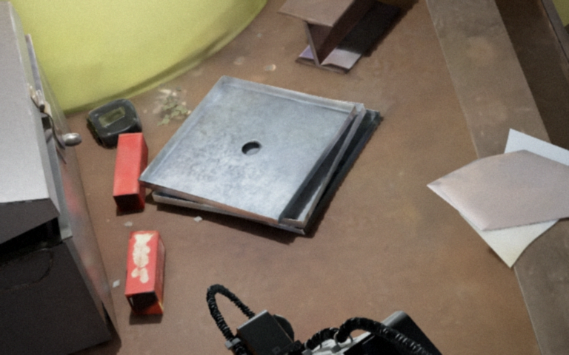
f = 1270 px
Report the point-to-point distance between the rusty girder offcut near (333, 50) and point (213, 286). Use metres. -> Best guess: 0.70 m.
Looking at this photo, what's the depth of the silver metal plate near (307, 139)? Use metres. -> It's roughly 1.79 m from the lens.
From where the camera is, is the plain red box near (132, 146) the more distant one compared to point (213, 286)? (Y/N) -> Y.
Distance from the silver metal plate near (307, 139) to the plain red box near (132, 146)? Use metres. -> Approximately 0.26 m.
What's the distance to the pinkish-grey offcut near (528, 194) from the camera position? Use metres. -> Somewhere near 1.54 m.
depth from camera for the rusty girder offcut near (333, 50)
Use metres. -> 1.95 m from the camera.
